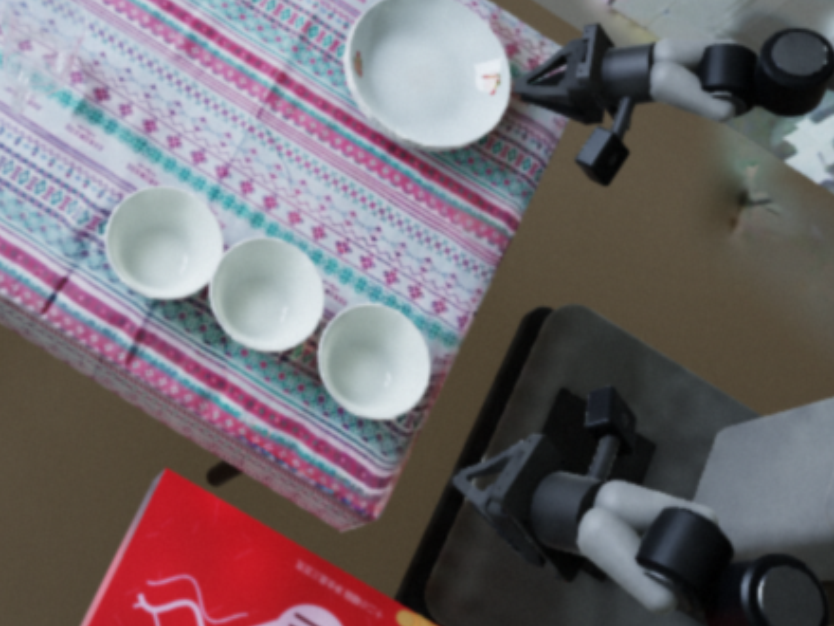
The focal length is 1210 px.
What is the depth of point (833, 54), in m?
1.068
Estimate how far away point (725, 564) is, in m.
0.837
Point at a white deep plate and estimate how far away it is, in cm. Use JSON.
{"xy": [419, 35], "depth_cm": 128.5}
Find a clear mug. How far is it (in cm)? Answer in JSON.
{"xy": [42, 67], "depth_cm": 109.5}
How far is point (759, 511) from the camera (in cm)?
124.0
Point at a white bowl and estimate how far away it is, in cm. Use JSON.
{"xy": [389, 355], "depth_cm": 115.1}
